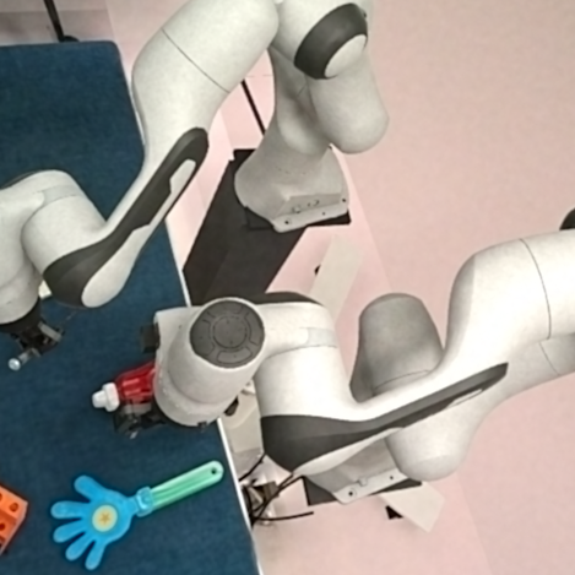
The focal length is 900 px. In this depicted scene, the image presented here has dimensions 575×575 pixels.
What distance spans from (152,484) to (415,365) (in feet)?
1.597

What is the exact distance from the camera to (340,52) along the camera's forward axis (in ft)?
3.406

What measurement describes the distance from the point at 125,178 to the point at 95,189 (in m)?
0.061

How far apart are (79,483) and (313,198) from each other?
64.0 centimetres

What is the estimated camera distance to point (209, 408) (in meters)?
0.945

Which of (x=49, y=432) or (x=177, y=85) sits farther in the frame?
(x=49, y=432)

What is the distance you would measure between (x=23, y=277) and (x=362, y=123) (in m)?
0.550

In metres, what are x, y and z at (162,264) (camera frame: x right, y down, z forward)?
(-0.218, -0.042, 1.575)

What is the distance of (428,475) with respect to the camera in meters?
1.164

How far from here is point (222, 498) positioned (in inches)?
56.69

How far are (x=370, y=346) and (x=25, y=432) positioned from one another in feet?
1.839

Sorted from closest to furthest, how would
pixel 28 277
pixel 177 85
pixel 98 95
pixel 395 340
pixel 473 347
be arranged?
pixel 473 347
pixel 177 85
pixel 28 277
pixel 395 340
pixel 98 95

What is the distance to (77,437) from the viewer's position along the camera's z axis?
1.415m

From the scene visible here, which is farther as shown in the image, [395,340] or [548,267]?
[395,340]

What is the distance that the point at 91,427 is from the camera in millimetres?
1427

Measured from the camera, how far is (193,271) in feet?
6.668

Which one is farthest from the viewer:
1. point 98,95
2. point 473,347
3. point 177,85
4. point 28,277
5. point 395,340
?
point 98,95

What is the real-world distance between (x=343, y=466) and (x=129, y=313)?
0.437 metres

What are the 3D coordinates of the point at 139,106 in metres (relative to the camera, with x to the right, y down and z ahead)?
(-0.168, -0.205, 1.006)

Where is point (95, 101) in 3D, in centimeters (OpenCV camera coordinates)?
(-36.2, -35.1, 167.3)

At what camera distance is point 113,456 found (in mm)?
1418

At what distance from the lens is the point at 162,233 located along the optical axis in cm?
160.0

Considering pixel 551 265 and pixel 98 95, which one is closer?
pixel 551 265
